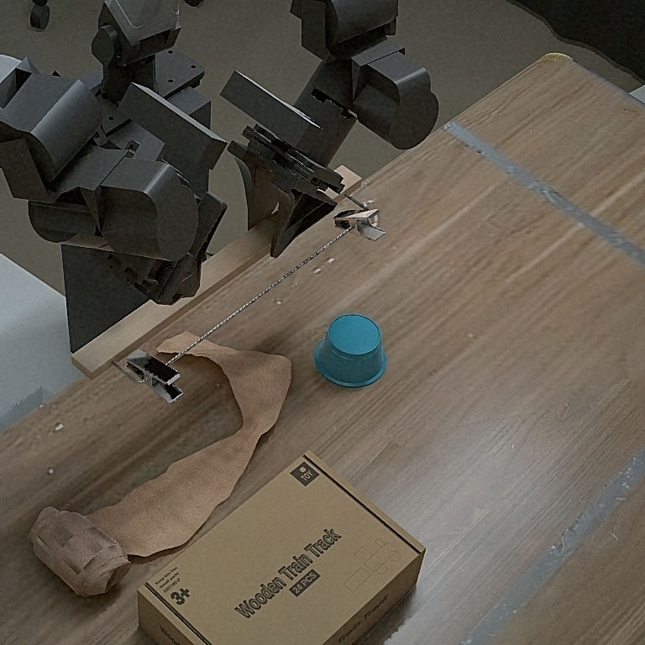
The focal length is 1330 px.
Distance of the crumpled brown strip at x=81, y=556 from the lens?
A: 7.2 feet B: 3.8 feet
B
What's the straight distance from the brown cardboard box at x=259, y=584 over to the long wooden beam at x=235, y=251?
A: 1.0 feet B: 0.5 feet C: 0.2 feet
A
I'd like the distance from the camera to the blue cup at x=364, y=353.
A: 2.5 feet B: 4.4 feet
B
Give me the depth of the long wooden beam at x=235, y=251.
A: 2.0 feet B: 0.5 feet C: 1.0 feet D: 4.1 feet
D
